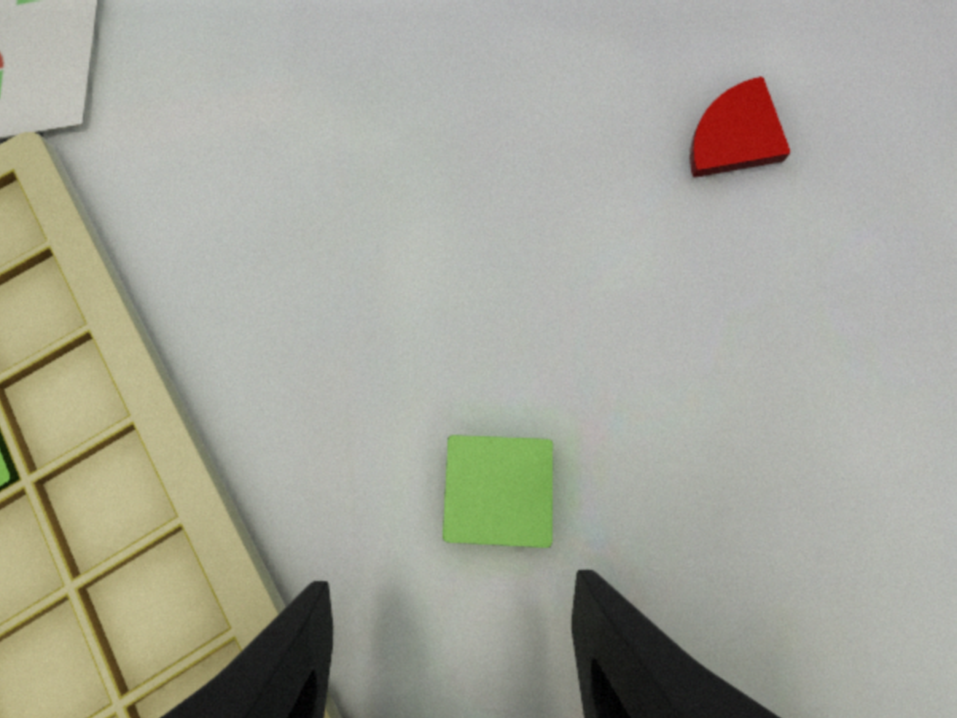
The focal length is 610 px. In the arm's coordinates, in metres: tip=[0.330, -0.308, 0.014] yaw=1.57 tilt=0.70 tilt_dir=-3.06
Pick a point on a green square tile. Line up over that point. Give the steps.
Green square tile: pixel (508, 494)
Where the gripper would land: (459, 591)
Offset right in the picture ≈ 0.011 m
Offset up in the picture ≈ 0.021 m
Picture right, in the arm's axes = (cos(yaw), sin(yaw)) = (cos(1.57), sin(1.57)) = (0.001, 1.000)
Picture up, in the arm's axes = (-sin(yaw), cos(yaw)) = (-1.000, 0.001)
Move = offset right × picture right + offset up × picture up = 0.011 × (0.001, 1.000) + 0.021 × (-1.000, 0.001) = (-0.021, 0.011) m
Target = tip + move = (0.330, -0.308) + (-0.021, 0.011) = (0.309, -0.297) m
Length of the move = √((-0.021)² + 0.011²) = 0.024 m
Already lined up (within 0.02 m)? 0.024 ≥ 0.02, so no
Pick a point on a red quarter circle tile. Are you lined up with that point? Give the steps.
Red quarter circle tile: pixel (730, 126)
Where the gripper would land: (459, 591)
Offset right in the picture ≈ 0.073 m
Offset up in the picture ≈ 0.118 m
Picture right, in the arm's axes = (cos(yaw), sin(yaw)) = (cos(1.57), sin(1.57)) = (0.001, 1.000)
Picture up, in the arm's axes = (-sin(yaw), cos(yaw)) = (-1.000, 0.001)
Move = offset right × picture right + offset up × picture up = 0.073 × (0.001, 1.000) + 0.118 × (-1.000, 0.001) = (-0.118, 0.073) m
Target = tip + move = (0.330, -0.308) + (-0.118, 0.073) = (0.212, -0.235) m
Length of the move = √((-0.118)² + 0.073²) = 0.139 m
Lined up (within 0.02 m)? 0.139 ≥ 0.02, so no
